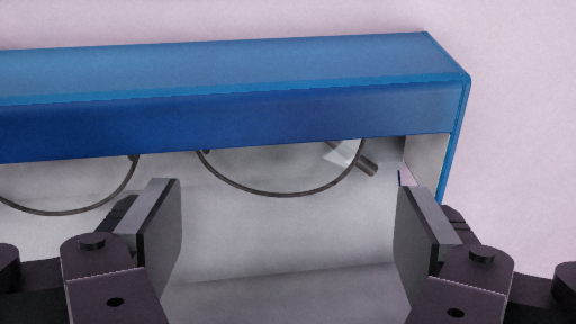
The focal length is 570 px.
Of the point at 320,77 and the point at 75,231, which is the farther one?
the point at 75,231

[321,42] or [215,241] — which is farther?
[215,241]

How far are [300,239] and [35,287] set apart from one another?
0.340 ft

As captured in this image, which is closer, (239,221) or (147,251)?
(147,251)

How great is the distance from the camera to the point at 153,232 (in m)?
0.13

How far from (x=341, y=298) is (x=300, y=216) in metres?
0.04

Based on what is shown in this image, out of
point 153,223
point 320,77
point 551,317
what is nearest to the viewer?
point 551,317

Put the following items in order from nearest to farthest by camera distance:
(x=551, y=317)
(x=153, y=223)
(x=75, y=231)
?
(x=551, y=317) → (x=153, y=223) → (x=75, y=231)

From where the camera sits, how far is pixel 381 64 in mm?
154

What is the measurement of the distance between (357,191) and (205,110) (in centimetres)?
7.6

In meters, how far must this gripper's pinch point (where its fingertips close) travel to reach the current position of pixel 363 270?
0.05

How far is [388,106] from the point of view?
150 millimetres

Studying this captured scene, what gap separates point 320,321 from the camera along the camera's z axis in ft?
0.50

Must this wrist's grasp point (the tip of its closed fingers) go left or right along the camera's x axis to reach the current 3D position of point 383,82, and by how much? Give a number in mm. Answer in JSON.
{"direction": "right", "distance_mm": 24}

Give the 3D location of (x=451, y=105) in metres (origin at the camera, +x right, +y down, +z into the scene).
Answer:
(0.044, -0.015, 0.153)

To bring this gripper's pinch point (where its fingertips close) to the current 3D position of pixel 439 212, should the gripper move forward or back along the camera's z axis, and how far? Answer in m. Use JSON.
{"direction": "back", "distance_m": 0.021}

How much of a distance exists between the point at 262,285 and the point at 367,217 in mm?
44

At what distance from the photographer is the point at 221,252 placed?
0.19 m

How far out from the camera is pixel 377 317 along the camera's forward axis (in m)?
0.15

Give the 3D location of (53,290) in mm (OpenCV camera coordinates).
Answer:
(-43, 24, 105)

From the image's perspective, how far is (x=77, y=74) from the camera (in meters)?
0.14

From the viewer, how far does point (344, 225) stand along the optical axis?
0.649ft

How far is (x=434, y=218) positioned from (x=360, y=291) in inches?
2.01

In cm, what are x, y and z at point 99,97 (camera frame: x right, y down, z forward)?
(-4.5, -1.5, 13.7)

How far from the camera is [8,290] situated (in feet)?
0.34

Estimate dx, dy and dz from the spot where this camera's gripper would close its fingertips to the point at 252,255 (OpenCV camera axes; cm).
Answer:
(-1.2, 1.6, 3.8)

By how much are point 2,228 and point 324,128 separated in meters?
0.11
